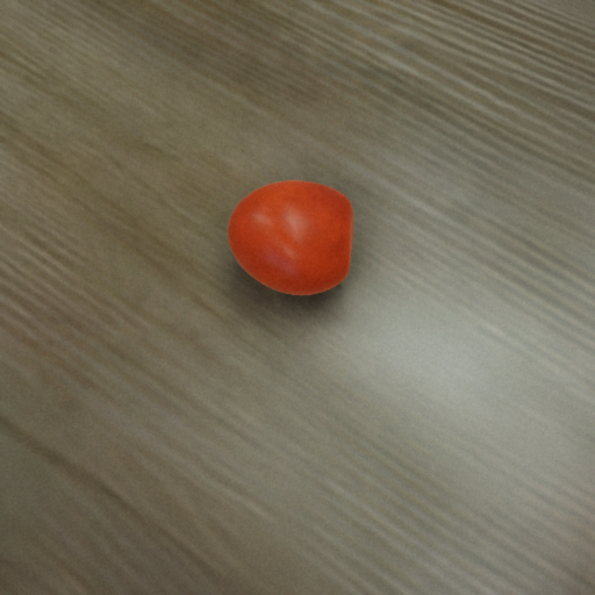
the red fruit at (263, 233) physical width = 4.0 cm
